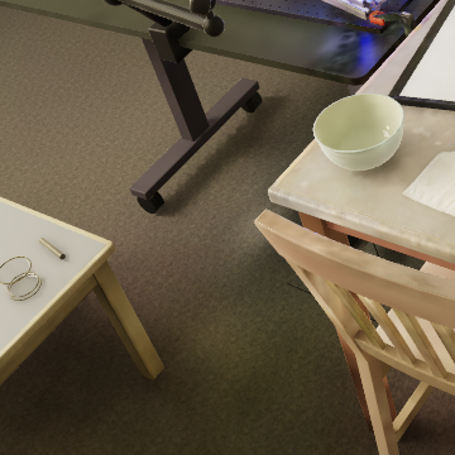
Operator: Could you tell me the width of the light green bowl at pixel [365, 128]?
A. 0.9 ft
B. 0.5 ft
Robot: B
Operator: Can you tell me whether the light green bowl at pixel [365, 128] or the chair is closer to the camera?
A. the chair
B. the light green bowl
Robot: A
